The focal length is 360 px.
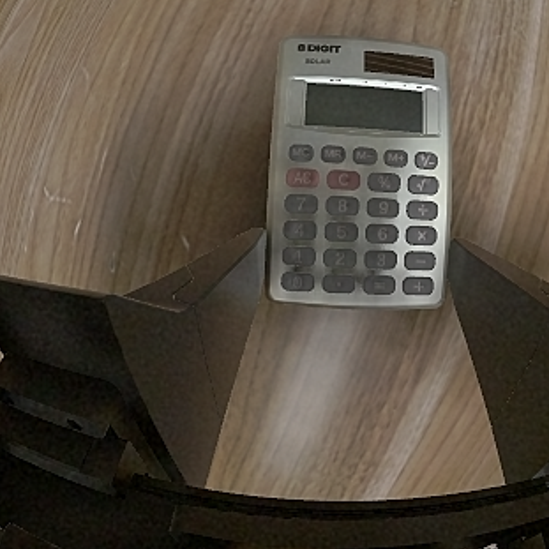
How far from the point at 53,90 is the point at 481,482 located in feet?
0.921

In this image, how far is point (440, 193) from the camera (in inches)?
3.90

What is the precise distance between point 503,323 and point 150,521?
0.259 feet

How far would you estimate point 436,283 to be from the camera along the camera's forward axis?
10.3 cm

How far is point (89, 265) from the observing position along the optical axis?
5.70 inches

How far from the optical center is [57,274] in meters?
0.147

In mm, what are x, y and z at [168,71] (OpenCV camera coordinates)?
(-47, -83, 131)

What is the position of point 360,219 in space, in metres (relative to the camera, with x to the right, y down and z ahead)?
(0.025, -0.016, 0.103)

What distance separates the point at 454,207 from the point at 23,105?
0.210 meters

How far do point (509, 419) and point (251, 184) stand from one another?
0.113 m

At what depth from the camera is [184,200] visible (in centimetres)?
13.6

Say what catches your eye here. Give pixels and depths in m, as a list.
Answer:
- calculator (396, 106): 0.098 m

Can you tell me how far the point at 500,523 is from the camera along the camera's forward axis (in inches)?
0.98

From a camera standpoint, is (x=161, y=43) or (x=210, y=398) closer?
(x=210, y=398)

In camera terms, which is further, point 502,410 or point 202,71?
point 202,71

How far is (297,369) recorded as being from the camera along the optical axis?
0.139m

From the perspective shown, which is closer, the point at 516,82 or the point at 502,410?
the point at 502,410

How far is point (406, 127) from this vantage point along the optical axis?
0.098 m
